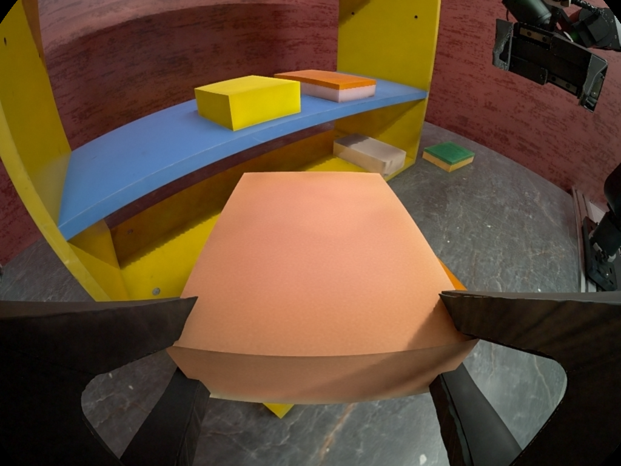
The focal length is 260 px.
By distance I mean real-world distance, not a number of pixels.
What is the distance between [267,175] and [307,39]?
626mm

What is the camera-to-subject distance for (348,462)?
0.134 m

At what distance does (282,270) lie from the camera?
66 mm

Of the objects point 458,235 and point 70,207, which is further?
point 458,235

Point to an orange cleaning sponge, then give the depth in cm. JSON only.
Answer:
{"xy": [345, 84], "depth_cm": 23.9}

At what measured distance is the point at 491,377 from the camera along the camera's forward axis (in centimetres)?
17.0

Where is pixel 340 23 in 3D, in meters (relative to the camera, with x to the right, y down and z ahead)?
(0.058, -0.406, 0.382)

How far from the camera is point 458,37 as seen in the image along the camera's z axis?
0.498m

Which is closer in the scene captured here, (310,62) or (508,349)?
(508,349)

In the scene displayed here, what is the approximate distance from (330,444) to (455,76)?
0.856 m

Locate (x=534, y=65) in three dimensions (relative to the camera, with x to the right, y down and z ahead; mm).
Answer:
(258, -192, 170)

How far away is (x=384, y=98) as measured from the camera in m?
0.281

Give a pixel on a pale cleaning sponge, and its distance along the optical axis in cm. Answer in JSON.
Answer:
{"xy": [378, 151], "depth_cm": 39.7}

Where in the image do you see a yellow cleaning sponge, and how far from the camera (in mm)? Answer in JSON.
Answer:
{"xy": [244, 99], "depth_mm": 178}

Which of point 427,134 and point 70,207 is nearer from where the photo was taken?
point 70,207

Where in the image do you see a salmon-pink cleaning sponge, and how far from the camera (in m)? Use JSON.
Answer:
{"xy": [345, 330], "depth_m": 0.051}

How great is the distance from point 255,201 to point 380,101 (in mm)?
256

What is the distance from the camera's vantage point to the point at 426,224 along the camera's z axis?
12.79 inches

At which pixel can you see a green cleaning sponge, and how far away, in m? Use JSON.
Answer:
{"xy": [455, 153], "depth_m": 0.456}

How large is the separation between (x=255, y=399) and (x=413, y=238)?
0.069 meters

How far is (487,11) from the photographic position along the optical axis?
0.386 meters

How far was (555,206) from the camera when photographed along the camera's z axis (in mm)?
373
